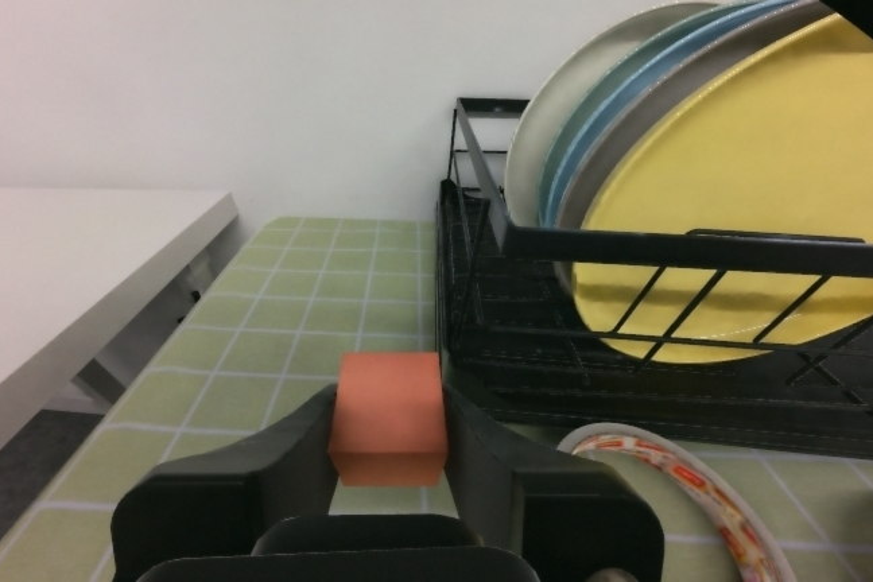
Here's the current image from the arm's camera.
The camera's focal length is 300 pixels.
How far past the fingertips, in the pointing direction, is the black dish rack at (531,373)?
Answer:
about 0.078 meters
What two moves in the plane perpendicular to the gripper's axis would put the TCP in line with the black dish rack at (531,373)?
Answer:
0.089 meters to the right, 0.021 meters down
